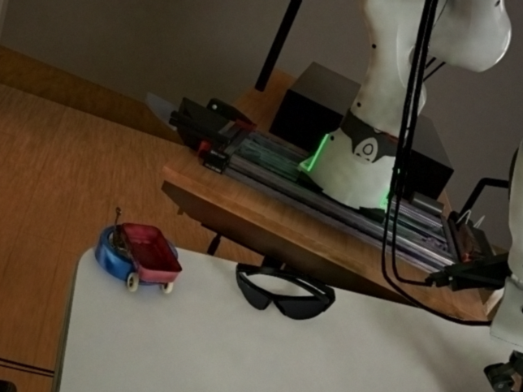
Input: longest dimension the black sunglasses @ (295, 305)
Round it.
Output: ~0.13 m.
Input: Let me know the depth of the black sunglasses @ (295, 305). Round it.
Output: ~0.79 m.
